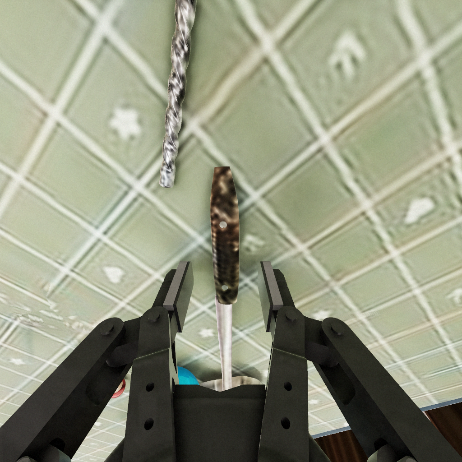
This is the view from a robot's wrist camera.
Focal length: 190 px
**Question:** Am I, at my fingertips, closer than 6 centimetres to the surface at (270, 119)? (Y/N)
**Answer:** N

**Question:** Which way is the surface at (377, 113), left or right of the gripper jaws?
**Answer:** right

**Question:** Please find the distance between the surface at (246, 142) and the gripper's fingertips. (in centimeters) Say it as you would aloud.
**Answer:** eight centimetres

